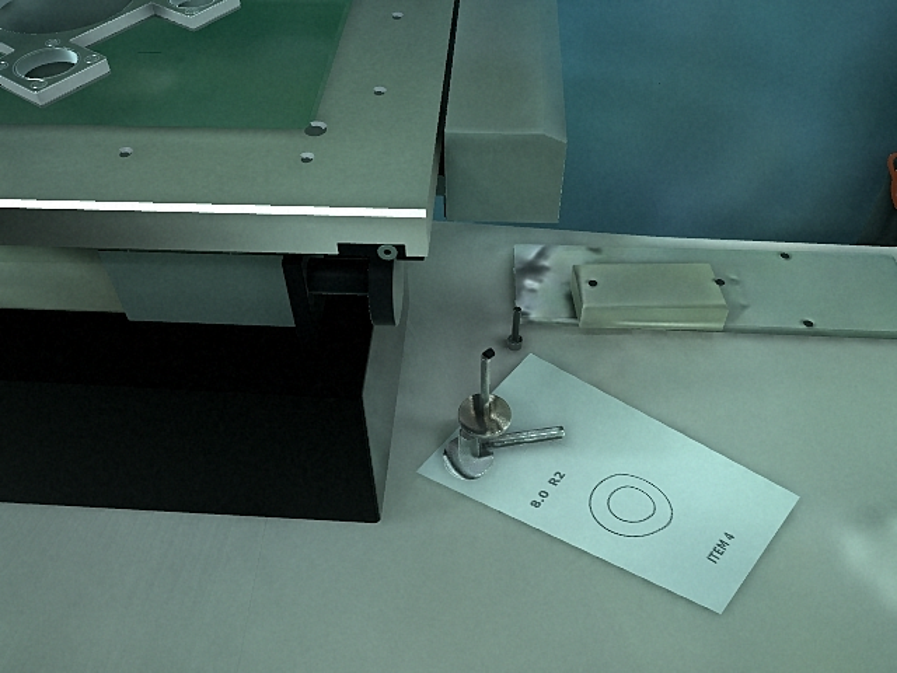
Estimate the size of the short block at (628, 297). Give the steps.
Real size ~ 11.0 cm
Edge pixels: (573, 297), (722, 297)
Size in the image = 722 - 573 = 149 px
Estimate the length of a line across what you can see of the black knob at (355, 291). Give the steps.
Real size ~ 4.9 cm
Edge pixels: (308, 291), (403, 291)
Size in the image = 403 - 308 = 95 px
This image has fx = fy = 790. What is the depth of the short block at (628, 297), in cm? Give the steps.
Depth = focal length * real size / size in the image = 790 * 11.0 / 149 = 58.3 cm
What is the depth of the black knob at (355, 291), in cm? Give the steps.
Depth = focal length * real size / size in the image = 790 * 4.9 / 95 = 40.7 cm
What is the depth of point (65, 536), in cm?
49.7
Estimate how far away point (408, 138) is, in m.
0.363
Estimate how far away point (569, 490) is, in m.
0.511
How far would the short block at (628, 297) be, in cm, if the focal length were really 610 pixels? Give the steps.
Depth = focal length * real size / size in the image = 610 * 11.0 / 149 = 45.0 cm
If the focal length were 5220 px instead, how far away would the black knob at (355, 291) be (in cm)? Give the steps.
Depth = focal length * real size / size in the image = 5220 * 4.9 / 95 = 269.2 cm
